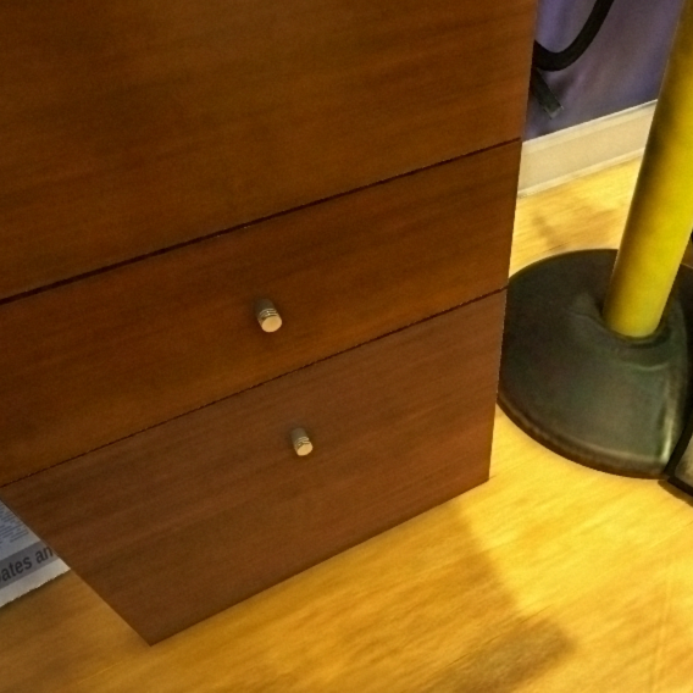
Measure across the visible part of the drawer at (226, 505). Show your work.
Physical size ≈ 34.8 cm
Edges: (70, 567), (496, 399)
Size in the image = √((496 - 70)² + (567 - 399)²) = 458 px
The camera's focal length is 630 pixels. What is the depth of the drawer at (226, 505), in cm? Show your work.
Depth = focal length · physical size / size in the image = 630 · 34.8 / 458 = 47.9 cm
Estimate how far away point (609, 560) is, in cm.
59.6
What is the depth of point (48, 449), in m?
0.360
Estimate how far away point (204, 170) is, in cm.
29.6
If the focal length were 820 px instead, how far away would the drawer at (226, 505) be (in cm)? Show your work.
Depth = focal length · physical size / size in the image = 820 · 34.8 / 458 = 62.3 cm
